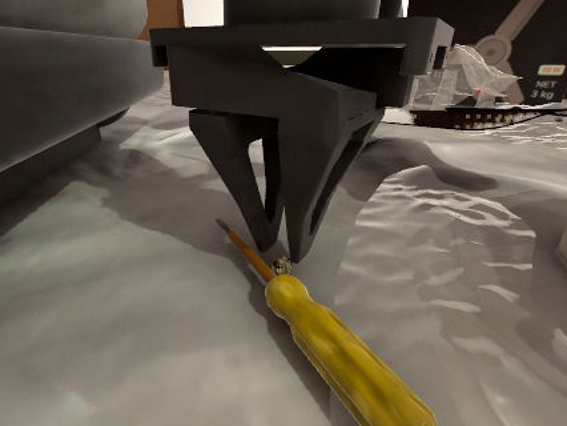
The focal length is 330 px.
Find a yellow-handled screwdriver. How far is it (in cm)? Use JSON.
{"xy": [373, 396], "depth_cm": 9.3}
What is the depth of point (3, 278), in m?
0.173
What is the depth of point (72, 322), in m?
0.142
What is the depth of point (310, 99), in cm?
10.2
